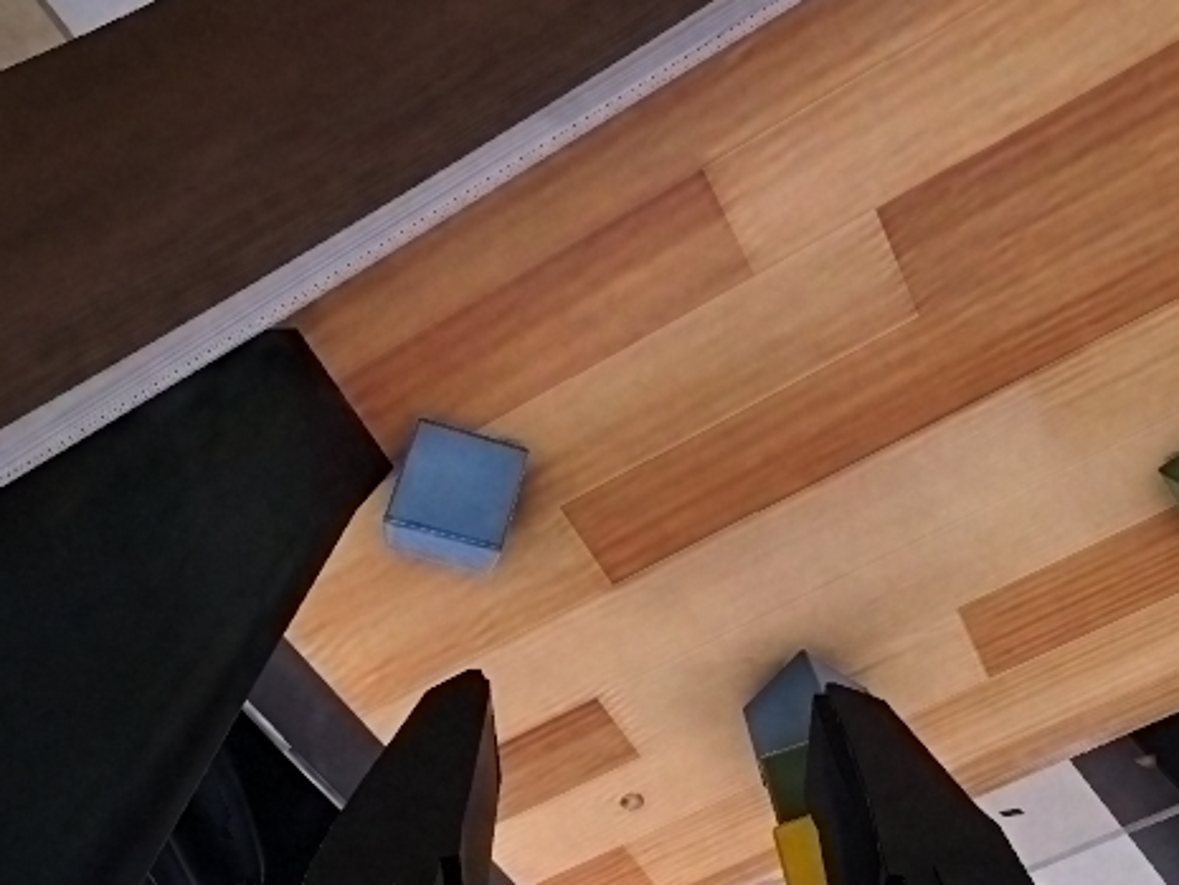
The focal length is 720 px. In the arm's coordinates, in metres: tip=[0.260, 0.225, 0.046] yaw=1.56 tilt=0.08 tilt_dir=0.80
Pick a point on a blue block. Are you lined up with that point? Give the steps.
Blue block: at (444, 508)
Going straight down, the gripper lands at: (629, 518)
Offset right in the picture ≈ -0.046 m
Offset up in the picture ≈ 0.014 m
Picture right, in the arm's axes = (cos(yaw), sin(yaw)) = (cos(1.56), sin(1.56)) = (0.011, 1.000)
Picture up, in the arm's axes = (-sin(yaw), cos(yaw)) = (-1.000, 0.011)
Move = offset right × picture right + offset up × picture up = -0.046 × (0.011, 1.000) + 0.014 × (-1.000, 0.011) = (-0.015, -0.046) m
Goal = tip + move = (0.260, 0.225) + (-0.015, -0.046) = (0.245, 0.179) m
Length of the move = √((-0.015)² + (-0.046)²) = 0.048 m
Lined up (within 0.02 m)? 0.048 ≥ 0.02, so no
